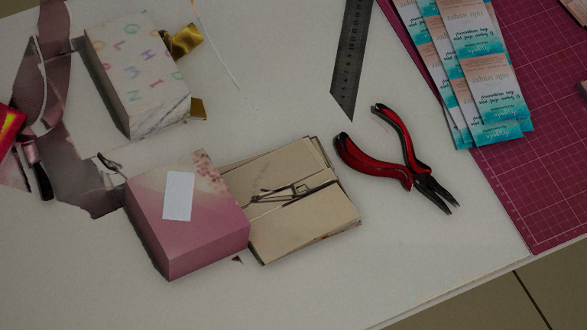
Prompt: For this image, determine the depth of the pink gift box at (x=229, y=234). Use m. Digits only.
Response: 1.18

Prompt: So how far away from us is the steel ruler at (x=353, y=30) in this picture, in m? Digits only.
Response: 1.35

Prompt: What's the length of the vector from the lettered gift box at (x=132, y=82) to the pink ribbon at (x=56, y=34), in m? Digits only.
Response: 0.13

Prompt: What's the length of the vector from the steel ruler at (x=353, y=30) to the spot at pixel (x=176, y=164), in m? Digits only.
Response: 0.26

